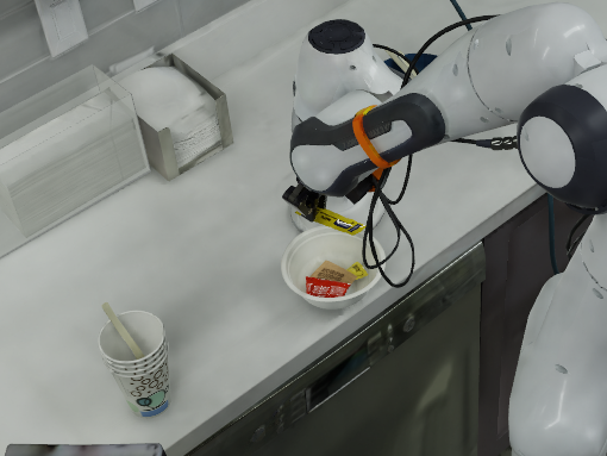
estimated depth of the beige cutlery seen at (x=137, y=349): 5.2 feet.
estimated depth of the yellow sachet seen at (x=321, y=216): 5.6 feet.
estimated depth of the napkin holder seen at (x=163, y=155): 6.3 feet.
